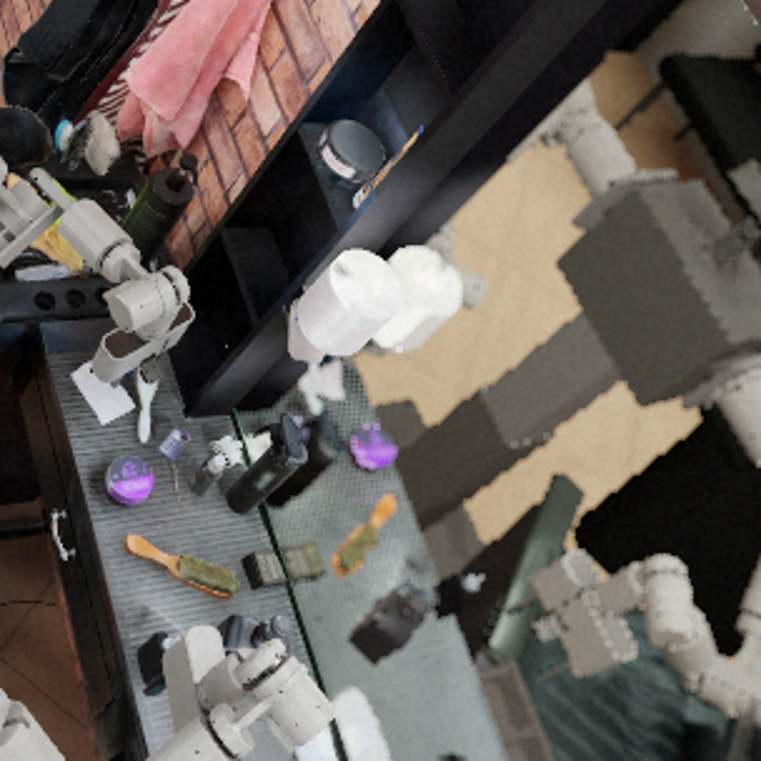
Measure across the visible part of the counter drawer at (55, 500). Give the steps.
Real size: about 53.4 cm
Endpoints: (29, 385), (104, 707)
Size in the image = sqrt((104 - 29)^2 + (707 - 385)^2) = 331 px
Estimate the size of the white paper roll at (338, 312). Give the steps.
Real size: about 14.9 cm
Endpoints: (310, 341), (387, 264)
Size in the image = sqrt((387 - 310)^2 + (341 - 264)^2) = 109 px
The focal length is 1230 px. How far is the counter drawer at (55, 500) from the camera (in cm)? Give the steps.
Distance = focal length * real size / size in the image = 1230 * 53.4 / 331 = 198.4 cm
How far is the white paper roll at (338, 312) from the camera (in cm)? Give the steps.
Distance = focal length * real size / size in the image = 1230 * 14.9 / 109 = 168.1 cm
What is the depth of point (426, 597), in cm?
164.9
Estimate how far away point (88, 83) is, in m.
2.245
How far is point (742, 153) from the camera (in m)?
1.211
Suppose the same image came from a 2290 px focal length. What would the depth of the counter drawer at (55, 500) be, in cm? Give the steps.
Distance = focal length * real size / size in the image = 2290 * 53.4 / 331 = 369.4 cm
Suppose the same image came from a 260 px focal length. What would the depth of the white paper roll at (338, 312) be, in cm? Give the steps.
Distance = focal length * real size / size in the image = 260 * 14.9 / 109 = 35.5 cm
